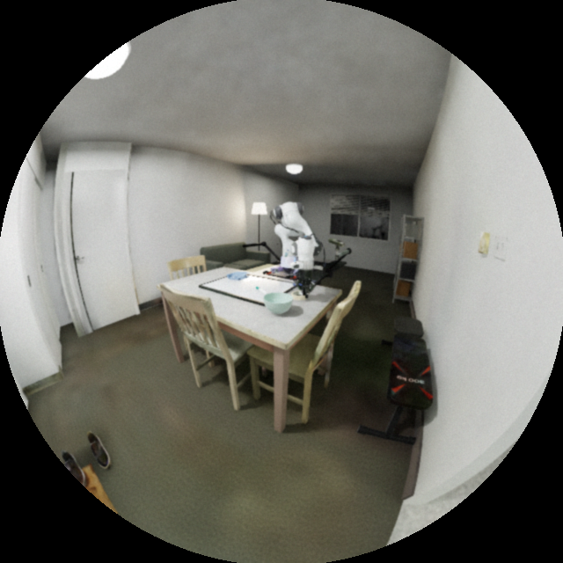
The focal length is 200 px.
<question>Compute the depth of the chair at pixel column 299, row 370 in camera coordinates.</question>
<answer>approximately 97.6 cm</answer>
<question>What distance separates pixel column 334, row 442 from the camera?</question>
<answer>approximately 89.2 cm</answer>
<question>Estimate the distance from the camera to pixel column 276, row 60.</question>
<answer>approximately 75.7 cm</answer>
<question>How far back from the lens is pixel column 466, row 165?</question>
<answer>approximately 69.7 cm</answer>
<question>Please tell me the depth of the green bowl at pixel column 275, row 299 as seen from the camera.</question>
<answer>approximately 105.0 cm</answer>
<question>Please report the distance between the lens and pixel column 461, row 310.</question>
<answer>approximately 82.4 cm</answer>
<question>i need the depth for pixel column 442, row 251</question>
<answer>approximately 138.7 cm</answer>
<question>How far is pixel column 436, row 342 from me, looking through this camera?</question>
<answer>approximately 114.8 cm</answer>
